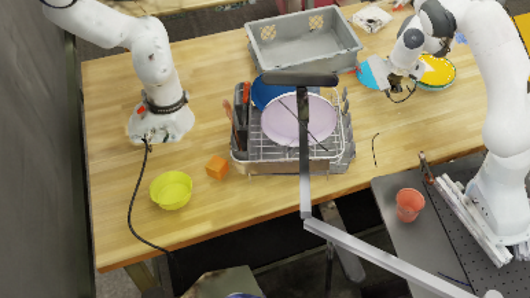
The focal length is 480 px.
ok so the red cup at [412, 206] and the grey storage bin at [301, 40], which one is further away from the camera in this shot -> My answer is the grey storage bin.
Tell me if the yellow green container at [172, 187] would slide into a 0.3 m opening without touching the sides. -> yes
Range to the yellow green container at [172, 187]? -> I'd estimate 1.5 m.
